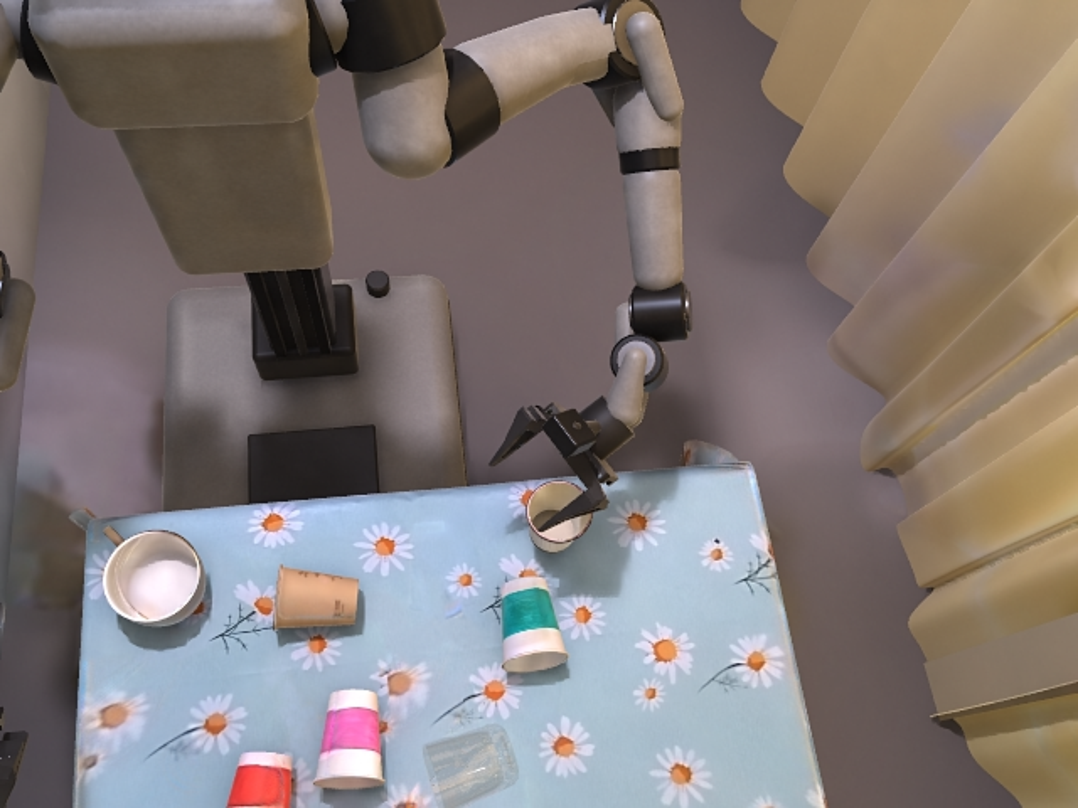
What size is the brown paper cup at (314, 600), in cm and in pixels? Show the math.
True size ≈ 9.1 cm
Endpoints: (274, 597), (357, 605)
Size in the image = √((357 - 274)² + (605 - 597)²) = 83 px
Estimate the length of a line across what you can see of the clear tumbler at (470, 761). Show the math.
True size ≈ 7.1 cm
Endpoints: (462, 732), (481, 799)
Size in the image = √((481 - 462)² + (799 - 732)²) = 70 px
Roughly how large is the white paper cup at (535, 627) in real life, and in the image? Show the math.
True size ≈ 11.2 cm
Endpoints: (535, 577), (535, 671)
Size in the image = 671 - 577 = 94 px
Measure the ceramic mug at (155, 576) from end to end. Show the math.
True size ≈ 10.8 cm
Endpoints: (103, 576), (205, 576)
Size in the image = 205 - 103 = 102 px
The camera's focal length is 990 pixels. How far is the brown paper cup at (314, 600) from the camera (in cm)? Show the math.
Depth = focal length · true size / size in the image = 990 · 9.1 / 83 = 108.5 cm
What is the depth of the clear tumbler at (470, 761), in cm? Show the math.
Depth = focal length · true size / size in the image = 990 · 7.1 / 70 = 100.4 cm
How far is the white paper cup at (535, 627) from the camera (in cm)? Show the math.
Depth = focal length · true size / size in the image = 990 · 11.2 / 94 = 118.0 cm
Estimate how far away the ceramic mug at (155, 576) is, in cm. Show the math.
Depth = focal length · true size / size in the image = 990 · 10.8 / 102 = 104.8 cm
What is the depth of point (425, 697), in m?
1.140
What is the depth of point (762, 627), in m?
1.206
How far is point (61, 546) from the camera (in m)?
1.662
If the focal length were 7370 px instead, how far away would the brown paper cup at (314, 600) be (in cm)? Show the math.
Depth = focal length · true size / size in the image = 7370 · 9.1 / 83 = 808.0 cm
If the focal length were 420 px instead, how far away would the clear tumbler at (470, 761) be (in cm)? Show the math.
Depth = focal length · true size / size in the image = 420 · 7.1 / 70 = 42.6 cm
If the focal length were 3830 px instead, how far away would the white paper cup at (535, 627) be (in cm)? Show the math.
Depth = focal length · true size / size in the image = 3830 · 11.2 / 94 = 456.3 cm
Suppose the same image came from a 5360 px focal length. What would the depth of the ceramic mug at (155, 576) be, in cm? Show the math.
Depth = focal length · true size / size in the image = 5360 · 10.8 / 102 = 567.5 cm
